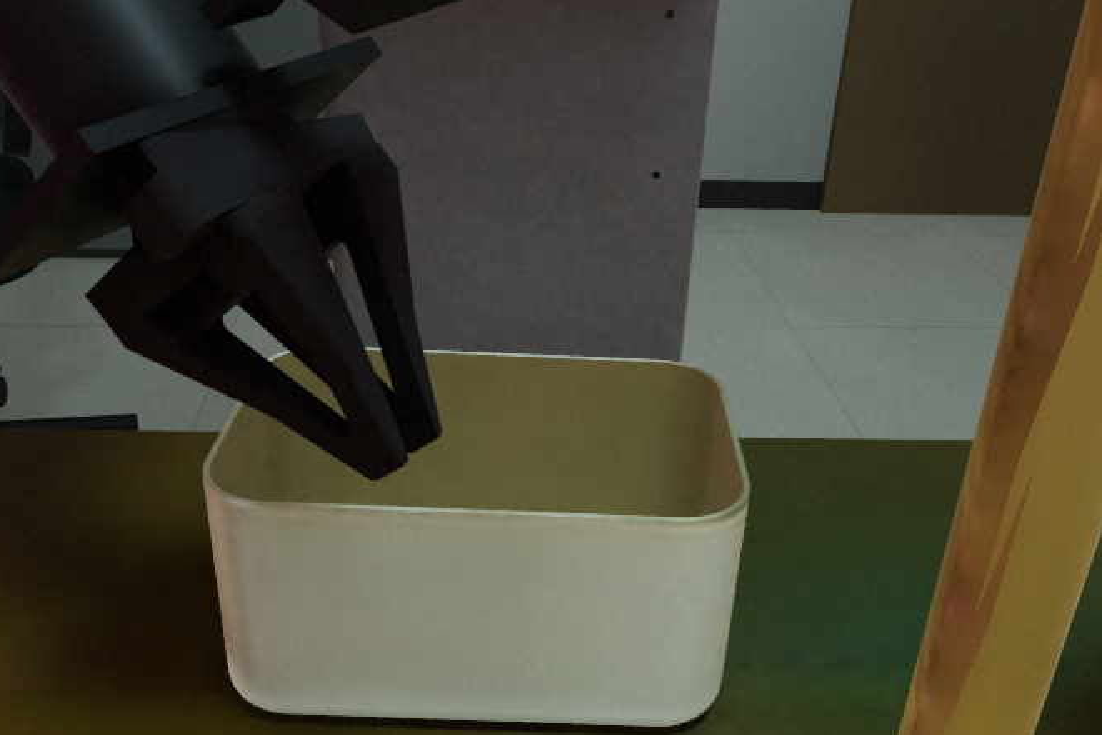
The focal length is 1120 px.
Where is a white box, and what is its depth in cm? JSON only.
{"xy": [629, 504], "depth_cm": 44.8}
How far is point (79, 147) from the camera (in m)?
0.234
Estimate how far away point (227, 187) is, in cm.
25.6
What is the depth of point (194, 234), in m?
0.252
